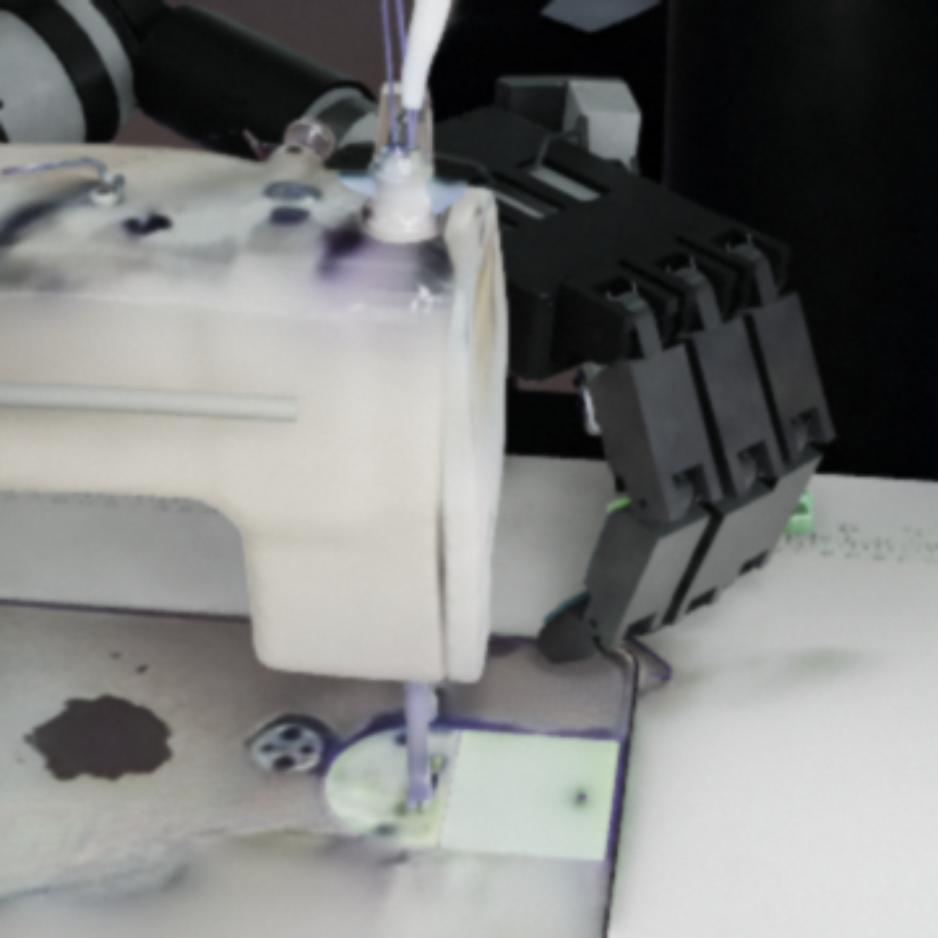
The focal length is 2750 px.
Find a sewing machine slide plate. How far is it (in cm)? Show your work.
Pixel: (519, 806)
Opposite edges: (451, 788), (612, 801)
Size in the image = √((612 − 451)² + (801 − 788)²) = 162 px
Physical size ≈ 5.6 cm
Distance from the camera = focal length × physical size ÷ size in the image = 2750 × 5.6 ÷ 162 = 95.1 cm
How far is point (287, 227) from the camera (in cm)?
80.2
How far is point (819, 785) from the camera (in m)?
0.953
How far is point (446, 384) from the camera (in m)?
0.801
